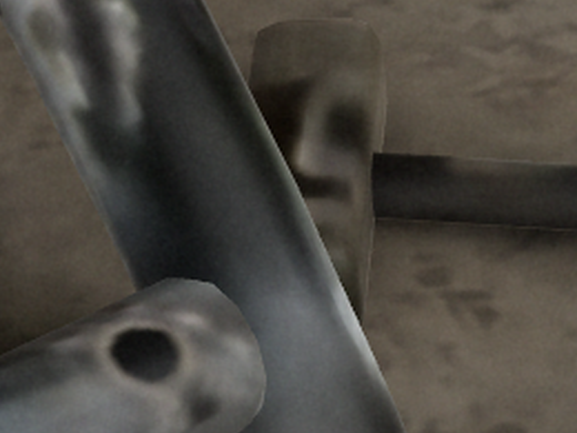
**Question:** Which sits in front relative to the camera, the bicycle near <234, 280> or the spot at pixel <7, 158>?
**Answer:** The bicycle near <234, 280>

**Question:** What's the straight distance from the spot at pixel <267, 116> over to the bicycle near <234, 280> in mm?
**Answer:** 568 millimetres

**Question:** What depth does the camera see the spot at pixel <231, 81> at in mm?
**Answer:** 370 millimetres

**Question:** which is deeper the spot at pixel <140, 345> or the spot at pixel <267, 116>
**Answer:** The spot at pixel <267, 116>

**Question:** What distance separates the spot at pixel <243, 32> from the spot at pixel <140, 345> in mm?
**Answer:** 695 millimetres

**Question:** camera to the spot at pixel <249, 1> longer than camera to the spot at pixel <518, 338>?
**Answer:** Yes

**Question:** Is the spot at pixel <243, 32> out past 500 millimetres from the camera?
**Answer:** Yes

